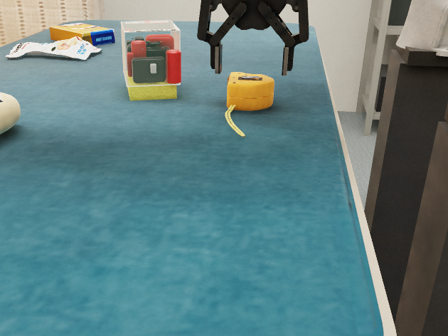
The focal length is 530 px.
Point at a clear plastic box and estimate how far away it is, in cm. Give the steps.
Position in the image: (156, 47)
Edges: (122, 54), (181, 52)
Size in pixels = sqrt((181 - 122)^2 + (54 - 52)^2) = 59 px
Real size ≈ 9.1 cm
Distance = focal length * real size / size in pixels = 530 * 9.1 / 59 = 81.7 cm
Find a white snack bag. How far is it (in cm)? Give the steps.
Position in the image: (30, 48)
Edges: (15, 45), (101, 49)
Size in pixels = sqrt((101 - 15)^2 + (49 - 45)^2) = 86 px
Real size ≈ 17.8 cm
Distance = focal length * real size / size in pixels = 530 * 17.8 / 86 = 109.7 cm
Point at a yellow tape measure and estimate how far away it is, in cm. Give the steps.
Position in the image: (246, 99)
Edges: (226, 90), (273, 93)
Size in pixels = sqrt((273 - 226)^2 + (93 - 90)^2) = 47 px
Real size ≈ 6.7 cm
Distance = focal length * real size / size in pixels = 530 * 6.7 / 47 = 75.6 cm
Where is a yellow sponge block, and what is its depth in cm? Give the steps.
Position in the image: (168, 92)
Edges: (128, 93), (176, 91)
Size in pixels = sqrt((176 - 128)^2 + (93 - 91)^2) = 48 px
Real size ≈ 7.1 cm
Distance = focal length * real size / size in pixels = 530 * 7.1 / 48 = 78.4 cm
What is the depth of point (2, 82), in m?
0.90
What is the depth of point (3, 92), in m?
0.85
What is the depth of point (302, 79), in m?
0.90
